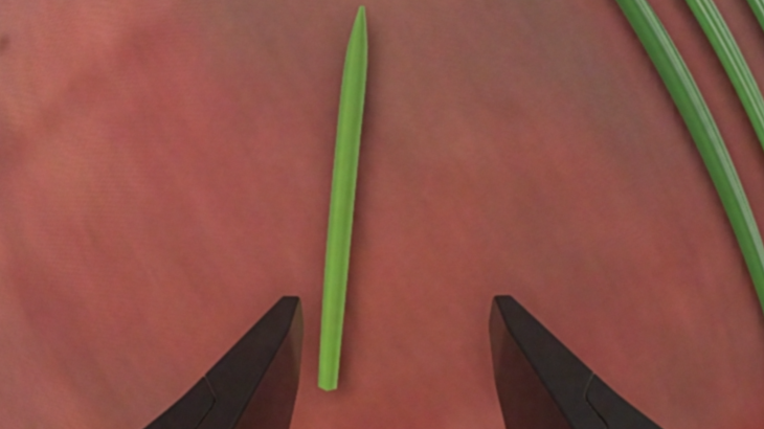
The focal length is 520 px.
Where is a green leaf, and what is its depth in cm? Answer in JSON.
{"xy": [331, 343], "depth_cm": 14.3}
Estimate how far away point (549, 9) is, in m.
0.143
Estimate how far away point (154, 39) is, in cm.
14.2
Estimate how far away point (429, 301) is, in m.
0.146
